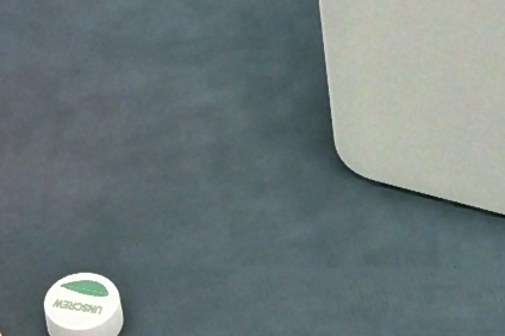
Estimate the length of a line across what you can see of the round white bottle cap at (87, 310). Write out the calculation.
Physical size ≈ 3.0 cm
Opposite edges: (46, 317), (121, 306)
Apparent size = √((121 − 46)² + (317 − 306)²) = 76 px
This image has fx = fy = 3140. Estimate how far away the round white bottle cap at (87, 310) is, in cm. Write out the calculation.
Depth = focal length × physical size / apparent size = 3140 × 3.0 / 76 = 123.9 cm
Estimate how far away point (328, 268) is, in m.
1.291
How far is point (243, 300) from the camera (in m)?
1.281
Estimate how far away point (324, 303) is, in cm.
127.8
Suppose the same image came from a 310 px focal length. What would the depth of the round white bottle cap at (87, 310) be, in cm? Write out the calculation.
Depth = focal length × physical size / apparent size = 310 × 3.0 / 76 = 12.2 cm
